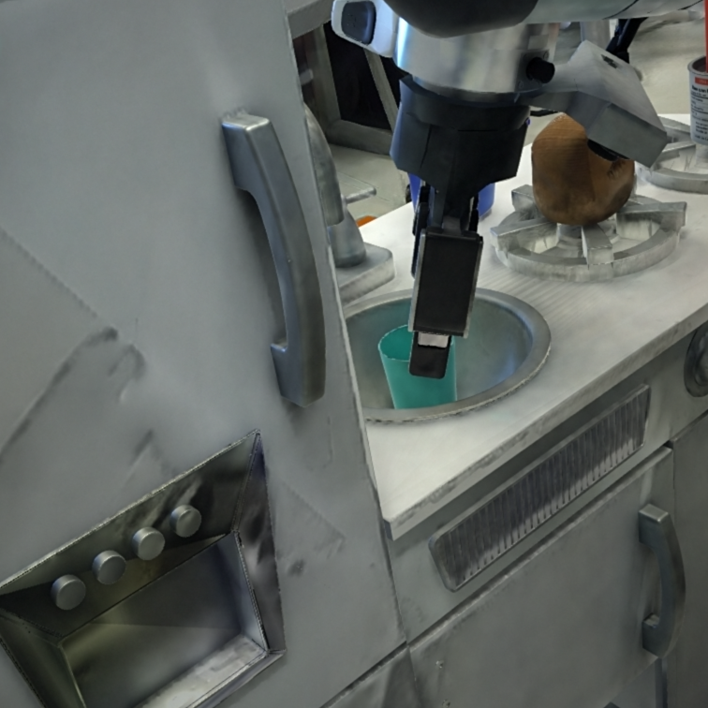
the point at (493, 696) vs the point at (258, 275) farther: the point at (493, 696)
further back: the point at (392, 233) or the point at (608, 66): the point at (392, 233)
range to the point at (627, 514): 26.9 inches
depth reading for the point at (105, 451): 16.1 inches
